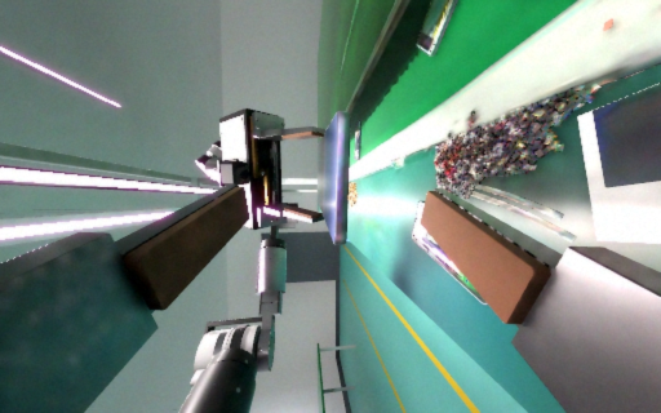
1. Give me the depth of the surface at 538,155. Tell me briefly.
Approximately 17.3 centimeters.
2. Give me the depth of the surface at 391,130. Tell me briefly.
Approximately 52.8 centimeters.
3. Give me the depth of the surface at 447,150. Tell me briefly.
Approximately 27.9 centimeters.
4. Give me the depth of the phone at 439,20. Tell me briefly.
Approximately 32.6 centimeters.
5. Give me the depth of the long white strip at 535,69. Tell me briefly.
Approximately 17.7 centimeters.
